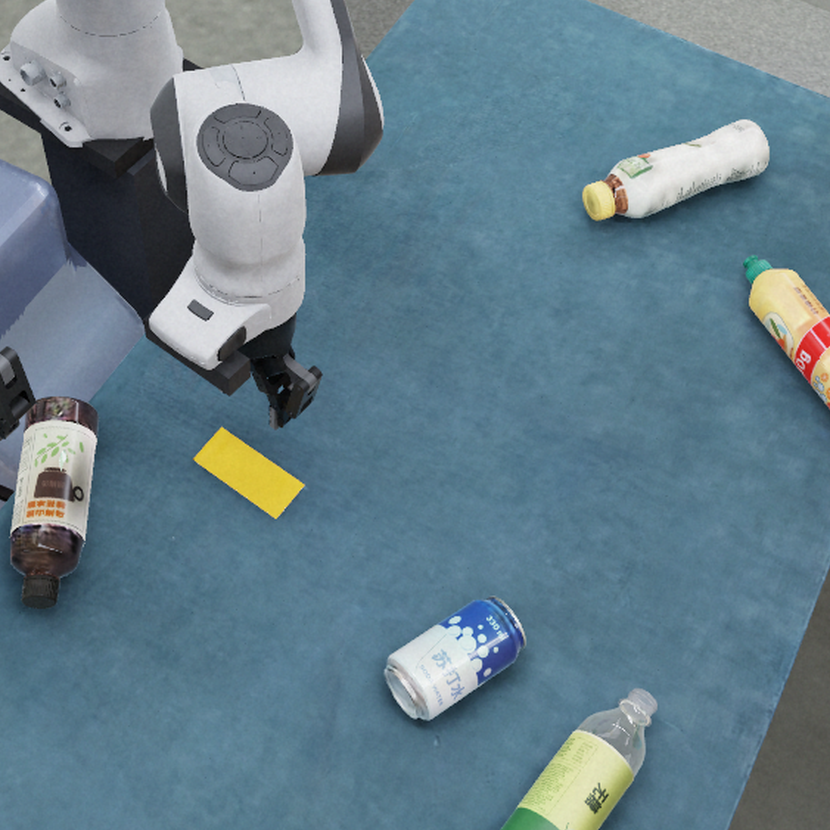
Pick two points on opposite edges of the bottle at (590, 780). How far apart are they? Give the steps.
True span ≈ 6.3 cm
Opposite edges: (556, 755), (618, 801)
Span in pixels = √((618 − 556)² + (801 − 755)²) = 77 px
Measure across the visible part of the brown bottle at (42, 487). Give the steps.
True span ≈ 6.4 cm
Opposite edges: (16, 484), (89, 493)
Span in pixels = √((89 − 16)² + (493 − 484)²) = 74 px
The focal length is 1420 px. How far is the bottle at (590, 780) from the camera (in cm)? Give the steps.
Depth = focal length × true span ÷ span in pixels = 1420 × 6.3 ÷ 77 = 116.2 cm
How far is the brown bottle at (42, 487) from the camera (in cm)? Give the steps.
Depth = focal length × true span ÷ span in pixels = 1420 × 6.4 ÷ 74 = 122.8 cm
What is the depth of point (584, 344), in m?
1.486
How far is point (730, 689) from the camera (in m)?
1.280
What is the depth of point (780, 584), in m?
1.345
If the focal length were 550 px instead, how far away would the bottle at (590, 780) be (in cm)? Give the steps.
Depth = focal length × true span ÷ span in pixels = 550 × 6.3 ÷ 77 = 45.0 cm
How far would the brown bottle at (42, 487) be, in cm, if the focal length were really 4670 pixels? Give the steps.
Depth = focal length × true span ÷ span in pixels = 4670 × 6.4 ÷ 74 = 403.9 cm
